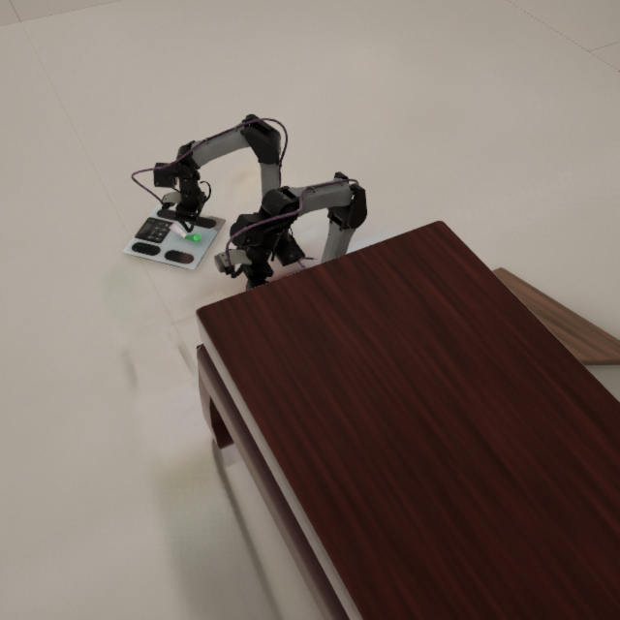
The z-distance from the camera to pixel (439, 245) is 1.6m.
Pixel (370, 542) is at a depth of 1.1m.
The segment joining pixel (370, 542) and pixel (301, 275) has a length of 0.6m.
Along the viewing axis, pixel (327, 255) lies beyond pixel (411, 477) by 0.7m.
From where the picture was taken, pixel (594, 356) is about 2.0m away.
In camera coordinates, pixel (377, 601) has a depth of 1.1m.
